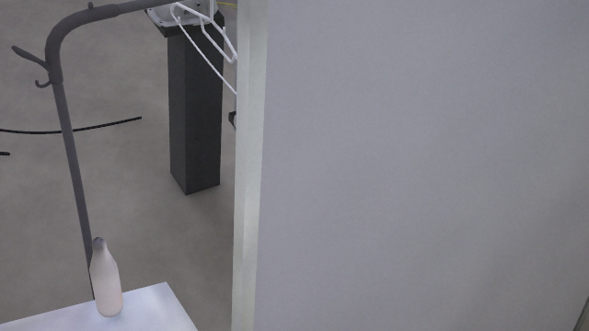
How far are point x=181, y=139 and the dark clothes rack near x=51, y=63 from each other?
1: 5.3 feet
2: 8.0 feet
1: 5.3 feet
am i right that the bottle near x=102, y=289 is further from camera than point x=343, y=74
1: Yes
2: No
1: Yes
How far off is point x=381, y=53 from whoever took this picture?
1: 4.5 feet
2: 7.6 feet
1: 4.5 feet
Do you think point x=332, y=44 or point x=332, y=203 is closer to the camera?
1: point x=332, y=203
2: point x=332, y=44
2: point x=332, y=44
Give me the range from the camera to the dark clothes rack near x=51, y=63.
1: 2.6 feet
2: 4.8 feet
2: 4.8 feet
